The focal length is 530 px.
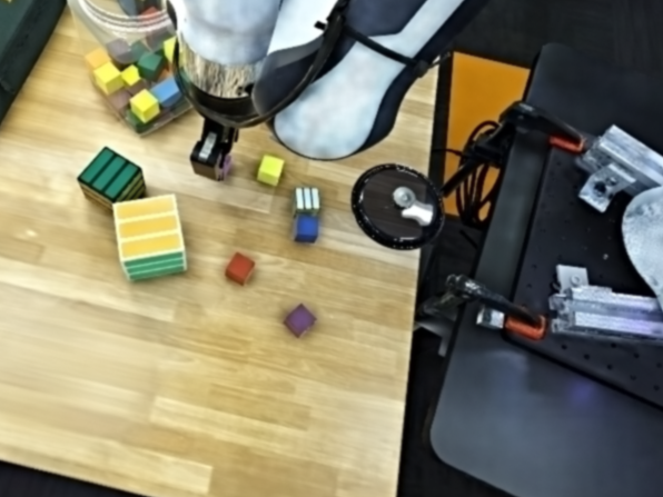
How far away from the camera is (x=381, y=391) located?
0.62 meters

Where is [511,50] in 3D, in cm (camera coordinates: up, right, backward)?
(67.8, 59.7, -189.2)

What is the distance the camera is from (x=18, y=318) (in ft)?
1.83

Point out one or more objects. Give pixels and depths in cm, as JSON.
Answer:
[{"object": "pot lid", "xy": [419, 210], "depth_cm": 70.1}, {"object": "dark green case", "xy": [1, 11], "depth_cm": 60.6}, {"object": "large puzzle cube", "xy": [146, 232], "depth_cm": 55.4}]

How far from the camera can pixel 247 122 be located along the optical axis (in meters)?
0.38

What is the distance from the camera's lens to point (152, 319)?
592 mm

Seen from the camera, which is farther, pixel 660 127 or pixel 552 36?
pixel 552 36

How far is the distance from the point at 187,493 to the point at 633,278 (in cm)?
55.2

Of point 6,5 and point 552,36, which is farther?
point 552,36

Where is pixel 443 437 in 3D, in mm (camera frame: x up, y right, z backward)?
(-192, 109, -580)

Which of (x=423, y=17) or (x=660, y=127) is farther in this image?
(x=660, y=127)

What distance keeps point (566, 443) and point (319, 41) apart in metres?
0.50

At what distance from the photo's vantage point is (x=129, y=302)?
59.2 centimetres

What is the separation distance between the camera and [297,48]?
1.075ft

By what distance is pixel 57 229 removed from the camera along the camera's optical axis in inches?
23.67

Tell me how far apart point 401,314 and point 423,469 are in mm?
816

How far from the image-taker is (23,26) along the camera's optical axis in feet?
2.02

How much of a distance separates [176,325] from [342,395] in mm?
202
